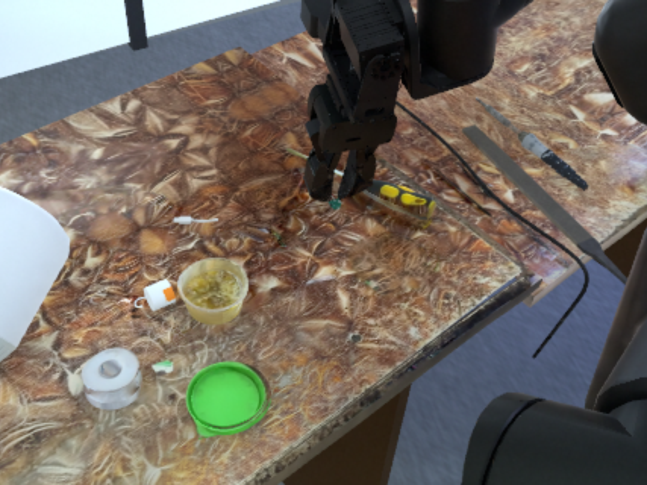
I need to know which of the white spool at x=123, y=379 and the grey flat metal file at x=535, y=194 is farther from the camera.
the grey flat metal file
How far apart, point to point, are the white spool at x=123, y=379 and the grey flat metal file at x=535, y=194? In mm, please. Spell it out.
five hundred sixty-seven millimetres
I want to know how far the surface at x=90, y=373 is from the camera. In mm, please. Spell it out.
seven hundred forty-six millimetres
Looking at this photo, what's the depth of the green round lid at x=228, y=384? In mm, please. Spell it out.
seven hundred seventy-seven millimetres
What's the spatial distance between the green round lid at x=228, y=384 and the surface at x=431, y=212? In mm, please. Spell it out.
three hundred twenty-four millimetres
